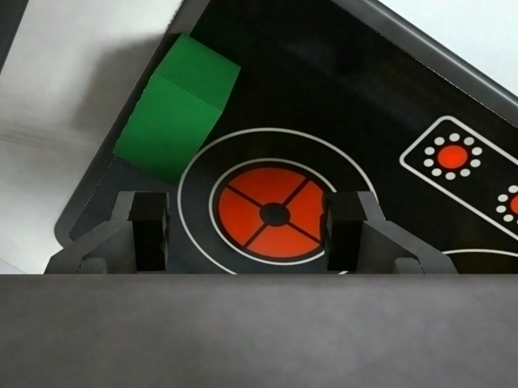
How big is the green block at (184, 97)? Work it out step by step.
True size ≈ 5.2 cm
Edge pixels: (143, 170), (212, 50)
Size in pixels = √((212 − 143)² + (170 − 50)²) = 138 px
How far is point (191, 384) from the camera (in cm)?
9.5
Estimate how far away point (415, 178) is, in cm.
22.7
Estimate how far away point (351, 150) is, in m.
0.225
